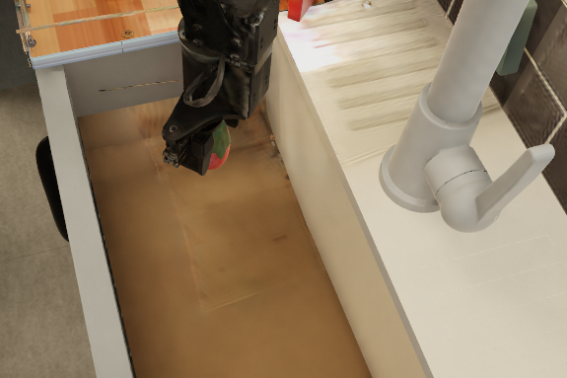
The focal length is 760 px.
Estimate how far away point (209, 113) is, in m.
0.452
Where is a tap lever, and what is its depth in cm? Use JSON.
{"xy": [473, 212], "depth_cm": 39.2}
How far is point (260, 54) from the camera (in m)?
0.413
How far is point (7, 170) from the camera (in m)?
1.079
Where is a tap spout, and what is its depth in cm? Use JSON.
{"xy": [495, 16], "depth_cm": 33.2}
